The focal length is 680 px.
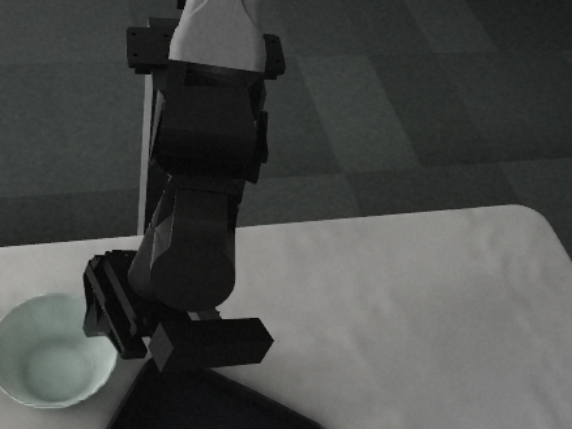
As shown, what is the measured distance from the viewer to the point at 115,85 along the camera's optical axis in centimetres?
197.2

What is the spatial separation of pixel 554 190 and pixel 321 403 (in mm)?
1588

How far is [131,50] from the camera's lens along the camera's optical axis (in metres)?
0.835

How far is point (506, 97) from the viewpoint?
7.548 ft

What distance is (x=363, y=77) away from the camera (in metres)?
2.220

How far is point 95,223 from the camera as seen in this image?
1657 mm

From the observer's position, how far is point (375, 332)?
0.757 metres

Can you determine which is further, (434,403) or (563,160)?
(563,160)

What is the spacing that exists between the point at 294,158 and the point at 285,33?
1.859ft

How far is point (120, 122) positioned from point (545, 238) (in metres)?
1.298

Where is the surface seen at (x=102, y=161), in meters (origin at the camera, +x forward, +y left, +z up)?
(1.784, 0.486, 0.141)

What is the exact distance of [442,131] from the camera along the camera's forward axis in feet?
6.992

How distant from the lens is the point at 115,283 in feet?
1.777

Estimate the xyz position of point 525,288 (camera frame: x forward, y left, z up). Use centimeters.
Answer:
(84.2, -28.8, -9.0)

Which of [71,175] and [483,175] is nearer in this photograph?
[71,175]

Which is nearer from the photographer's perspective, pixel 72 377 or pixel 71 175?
pixel 72 377

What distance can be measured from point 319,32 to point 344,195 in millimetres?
715

